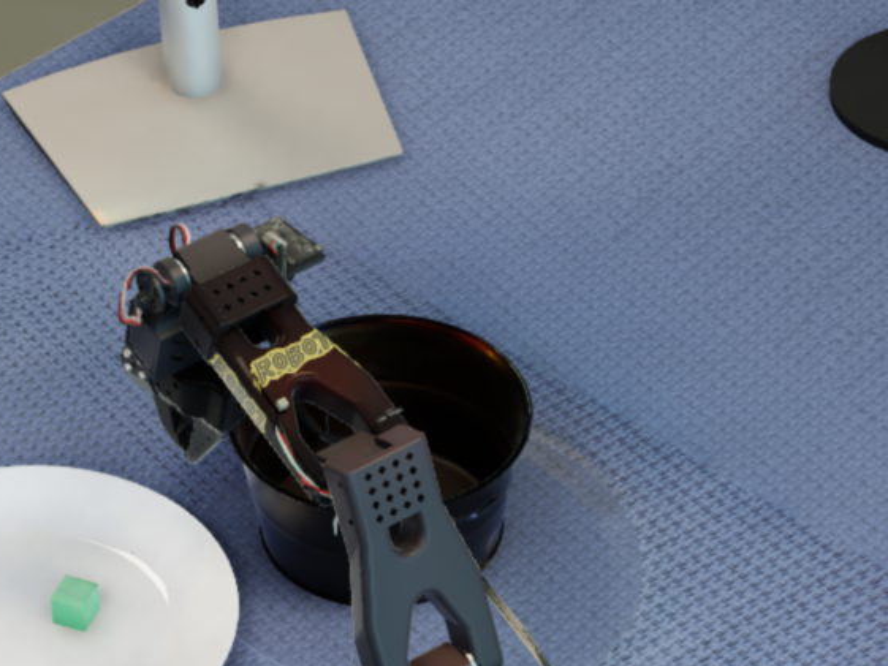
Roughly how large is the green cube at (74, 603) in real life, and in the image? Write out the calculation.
True size ≈ 2.8 cm
Edge pixels: (68, 627), (81, 579)
Size in pixels = √((81 - 68)² + (627 - 579)²) = 50 px
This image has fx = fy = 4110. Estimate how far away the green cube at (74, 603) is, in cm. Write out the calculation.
Distance from the camera = focal length × true size / size in pixels = 4110 × 2.8 / 50 = 230.2 cm
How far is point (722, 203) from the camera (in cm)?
256.4
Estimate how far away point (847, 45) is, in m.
2.689
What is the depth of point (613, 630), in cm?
227.2
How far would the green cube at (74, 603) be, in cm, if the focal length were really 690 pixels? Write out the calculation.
Distance from the camera = focal length × true size / size in pixels = 690 × 2.8 / 50 = 38.6 cm
